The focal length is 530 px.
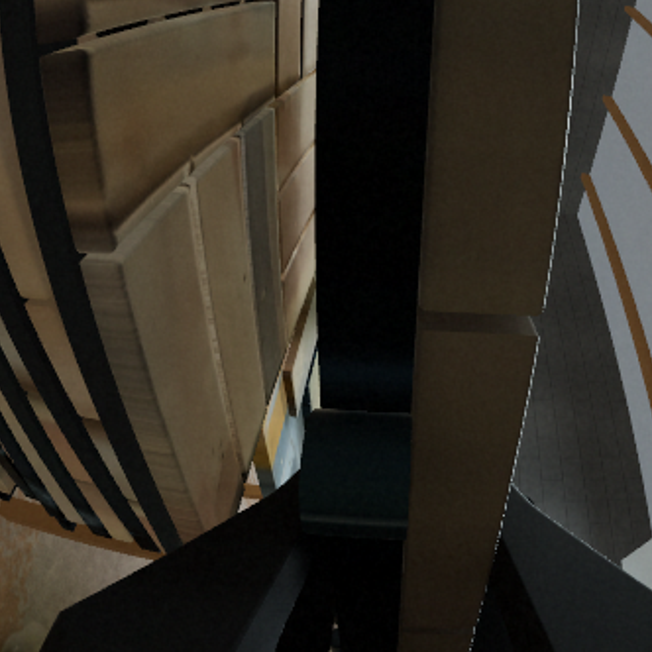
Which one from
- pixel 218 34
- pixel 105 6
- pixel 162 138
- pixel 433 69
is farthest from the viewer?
pixel 218 34

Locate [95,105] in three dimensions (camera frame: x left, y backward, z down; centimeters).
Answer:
(5.0, -9.8, -4.5)

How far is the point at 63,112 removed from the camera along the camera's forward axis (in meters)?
0.096

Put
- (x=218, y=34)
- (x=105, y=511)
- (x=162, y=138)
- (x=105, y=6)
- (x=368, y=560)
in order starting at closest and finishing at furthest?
(x=368, y=560) < (x=105, y=6) < (x=162, y=138) < (x=218, y=34) < (x=105, y=511)

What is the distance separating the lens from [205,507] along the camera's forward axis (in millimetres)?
185

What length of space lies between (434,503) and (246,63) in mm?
178

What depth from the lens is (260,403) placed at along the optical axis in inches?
10.12

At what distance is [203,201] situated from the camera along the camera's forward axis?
16.6 centimetres

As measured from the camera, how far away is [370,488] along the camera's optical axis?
0.136 feet

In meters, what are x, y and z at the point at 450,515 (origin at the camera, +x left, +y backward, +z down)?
(-0.014, -0.058, 0.022)

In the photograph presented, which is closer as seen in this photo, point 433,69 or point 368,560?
point 433,69

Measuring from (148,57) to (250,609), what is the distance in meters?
0.120

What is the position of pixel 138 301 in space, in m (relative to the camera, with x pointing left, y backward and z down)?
(0.048, -0.130, -0.006)

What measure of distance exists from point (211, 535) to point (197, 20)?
0.138 metres

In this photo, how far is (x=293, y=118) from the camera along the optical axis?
268 millimetres

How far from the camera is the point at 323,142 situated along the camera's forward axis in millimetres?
41

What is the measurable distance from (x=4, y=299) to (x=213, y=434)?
9.1 centimetres

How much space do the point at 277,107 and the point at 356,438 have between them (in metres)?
0.223

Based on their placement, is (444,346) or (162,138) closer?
(444,346)

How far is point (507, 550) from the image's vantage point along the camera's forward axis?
0.060 meters

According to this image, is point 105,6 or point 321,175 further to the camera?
point 105,6

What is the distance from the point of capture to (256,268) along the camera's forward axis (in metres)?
0.234

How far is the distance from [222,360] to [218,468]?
0.042 m
